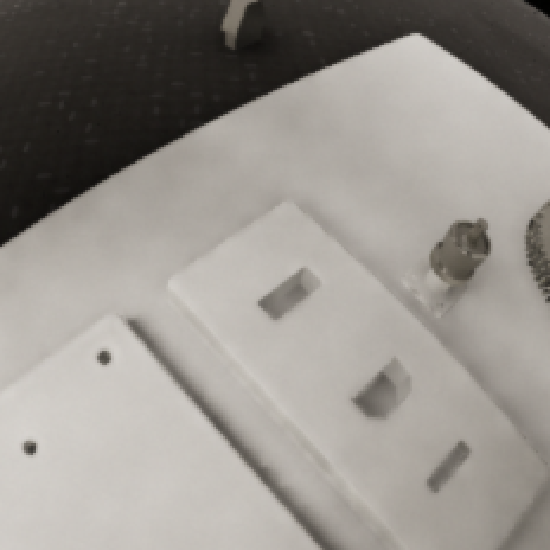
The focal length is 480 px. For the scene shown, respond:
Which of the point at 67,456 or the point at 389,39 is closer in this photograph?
the point at 67,456

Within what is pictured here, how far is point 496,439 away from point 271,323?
72mm

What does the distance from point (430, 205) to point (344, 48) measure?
0.112m

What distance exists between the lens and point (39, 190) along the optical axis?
16.1 centimetres

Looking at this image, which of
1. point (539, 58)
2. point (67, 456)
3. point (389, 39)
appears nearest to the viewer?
point (67, 456)

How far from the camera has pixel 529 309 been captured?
0.515 ft

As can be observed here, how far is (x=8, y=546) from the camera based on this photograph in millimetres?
88

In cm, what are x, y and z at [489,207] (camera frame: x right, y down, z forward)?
(8.5, -2.9, 17.9)

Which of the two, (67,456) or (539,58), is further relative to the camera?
(539,58)

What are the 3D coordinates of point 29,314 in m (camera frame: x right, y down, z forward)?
(-0.072, 0.010, 0.128)

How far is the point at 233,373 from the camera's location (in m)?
0.128

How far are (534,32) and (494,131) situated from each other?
181 mm

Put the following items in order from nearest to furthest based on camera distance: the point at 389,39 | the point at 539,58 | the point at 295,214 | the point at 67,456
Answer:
1. the point at 67,456
2. the point at 295,214
3. the point at 389,39
4. the point at 539,58

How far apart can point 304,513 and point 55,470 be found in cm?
6.3

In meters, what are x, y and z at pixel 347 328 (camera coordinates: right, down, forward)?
(0.020, 0.014, 0.132)

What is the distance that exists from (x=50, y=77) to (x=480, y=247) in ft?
0.630

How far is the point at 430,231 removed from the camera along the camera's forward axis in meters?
0.167

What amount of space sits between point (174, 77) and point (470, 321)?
0.518ft

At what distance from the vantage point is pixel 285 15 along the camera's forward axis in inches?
9.70

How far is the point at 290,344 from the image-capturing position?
4.99 inches

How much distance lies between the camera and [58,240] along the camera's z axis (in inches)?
5.63

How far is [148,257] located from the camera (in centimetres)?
14.4

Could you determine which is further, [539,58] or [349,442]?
[539,58]
